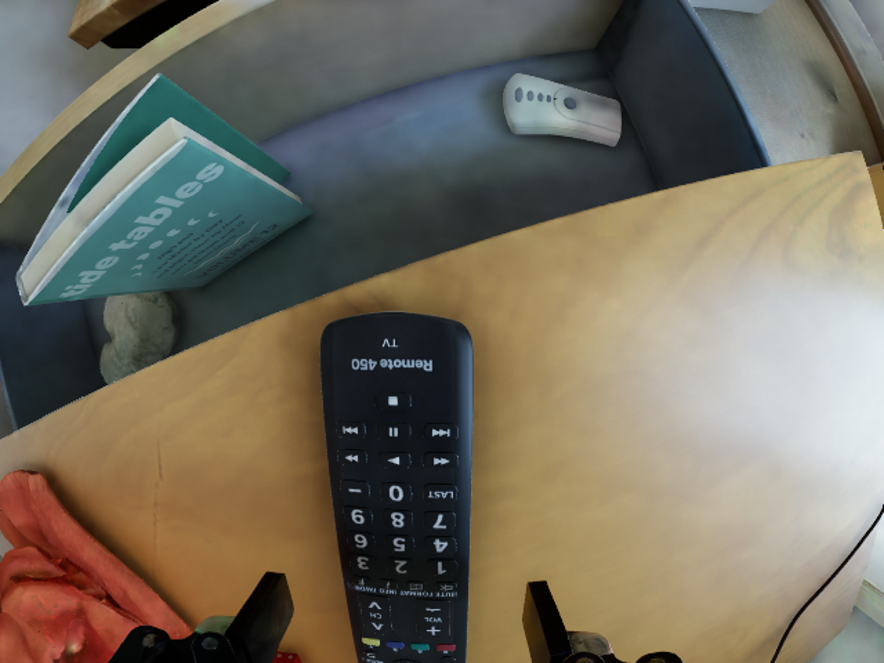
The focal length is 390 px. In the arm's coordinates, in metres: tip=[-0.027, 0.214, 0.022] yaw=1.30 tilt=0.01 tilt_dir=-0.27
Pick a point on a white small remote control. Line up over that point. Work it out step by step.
White small remote control: pixel (529, 100)
Spot straight below the gripper: (410, 547)
Gap right in the picture: about 0.096 m
Gap up in the picture: about 0.304 m
Picture right, in the arm's axes = (cos(yaw), sin(yaw)) = (cos(1.30), sin(1.30)) = (0.267, 0.964)
Picture up, in the arm's axes = (-sin(yaw), cos(yaw)) = (-0.964, 0.267)
Move = gap right * picture right + gap up * picture up = 0.096 * (0.267, 0.964) + 0.304 * (-0.964, 0.267) = (-0.267, 0.174) m
New position = tip + move = (-0.027, 0.214) + (-0.267, 0.174) = (-0.294, 0.388) m
Distance to move = sqrt((-0.267)^2 + 0.174^2) = 0.319 m
Lined up already (within 0.02 m)? 0.319 >= 0.02, so no
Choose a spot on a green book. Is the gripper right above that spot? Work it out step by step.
Green book: pixel (169, 171)
Spot straight below the gripper: (410, 547)
Gap right in the picture: about -0.121 m
Gap up in the picture: about 0.170 m
Picture right, in the arm's axes = (cos(yaw), sin(yaw)) = (cos(1.30), sin(1.30)) = (0.267, 0.964)
Picture up, in the arm's axes = (-sin(yaw), cos(yaw)) = (-0.964, 0.267)
Move = gap right * picture right + gap up * picture up = -0.121 * (0.267, 0.964) + 0.170 * (-0.964, 0.267) = (-0.196, -0.071) m
New position = tip + move = (-0.027, 0.214) + (-0.196, -0.071) = (-0.223, 0.143) m
Distance to move = sqrt((-0.196)^2 + (-0.071)^2) = 0.208 m
Lined up (within 0.02 m)? 0.208 >= 0.02, so no
